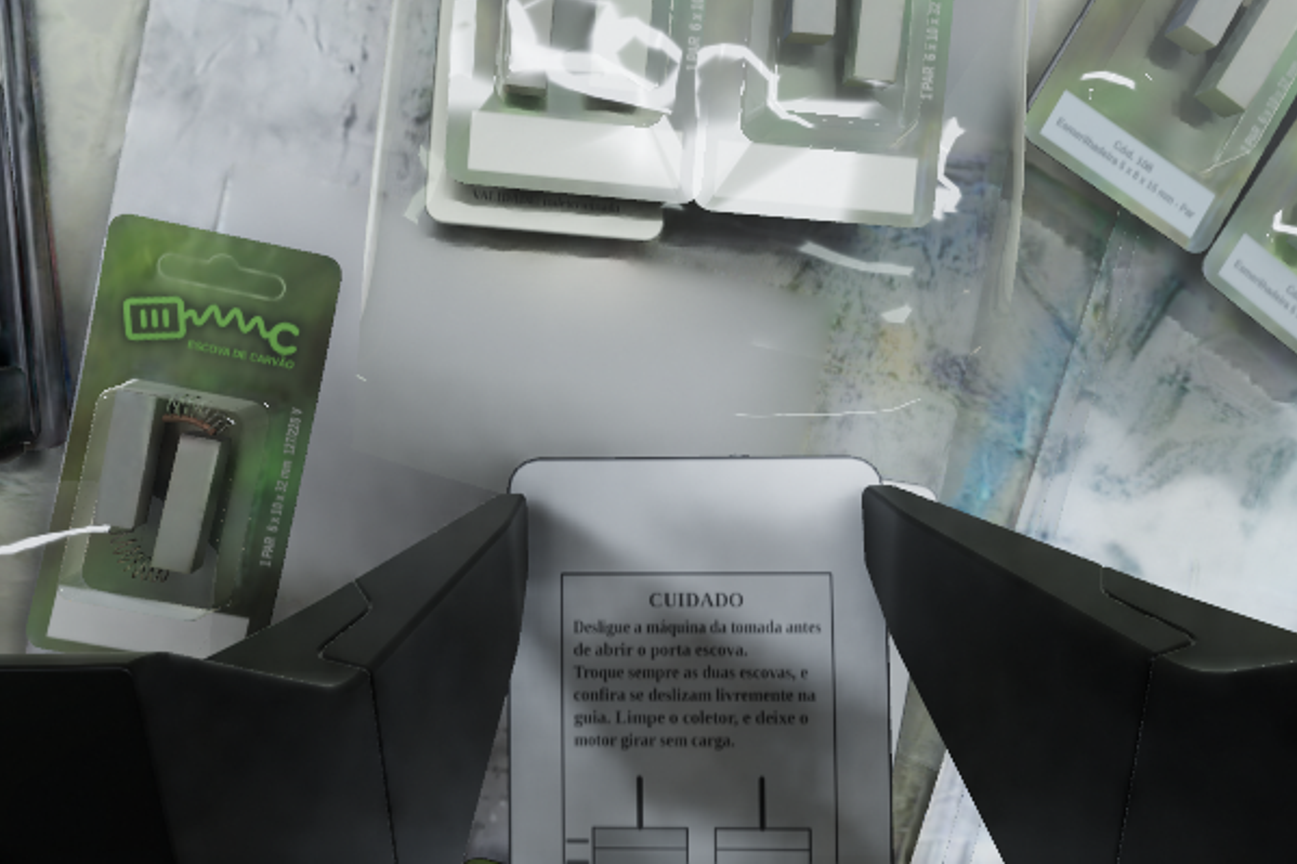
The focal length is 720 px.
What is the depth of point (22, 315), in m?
0.165
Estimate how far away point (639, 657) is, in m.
0.104
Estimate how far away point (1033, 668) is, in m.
0.066
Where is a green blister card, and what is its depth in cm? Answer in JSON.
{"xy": [178, 306], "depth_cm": 17.1}
